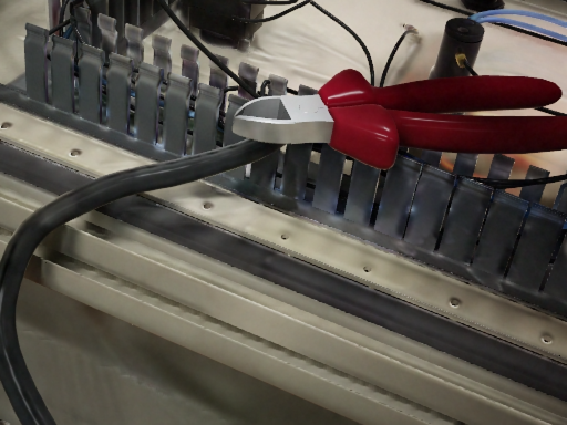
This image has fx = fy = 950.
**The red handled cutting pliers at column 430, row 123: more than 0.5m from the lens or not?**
no

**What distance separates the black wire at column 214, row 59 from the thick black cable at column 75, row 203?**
0.090m or so.

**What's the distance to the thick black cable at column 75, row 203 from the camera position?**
Depth: 0.378m.

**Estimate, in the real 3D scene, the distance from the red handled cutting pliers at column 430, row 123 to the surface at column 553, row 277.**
My estimate is 0.080m.

